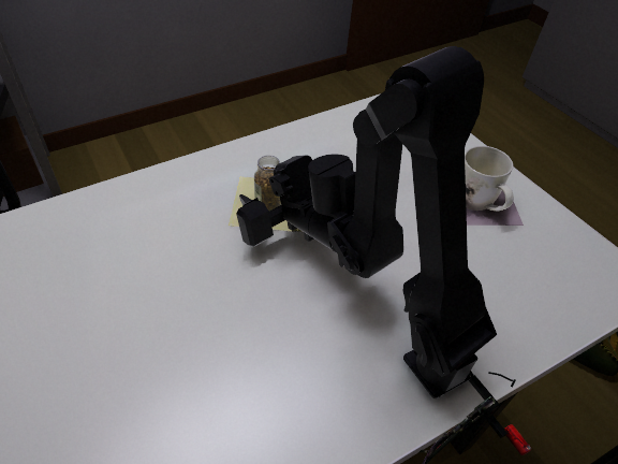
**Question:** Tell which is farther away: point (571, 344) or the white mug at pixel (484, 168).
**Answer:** the white mug at pixel (484, 168)

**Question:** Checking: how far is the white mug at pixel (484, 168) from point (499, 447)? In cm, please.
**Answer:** 82.9 centimeters

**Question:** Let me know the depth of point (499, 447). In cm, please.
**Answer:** 134.4 centimeters

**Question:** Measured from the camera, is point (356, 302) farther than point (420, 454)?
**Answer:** no

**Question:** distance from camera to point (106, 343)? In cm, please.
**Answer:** 66.0 centimeters

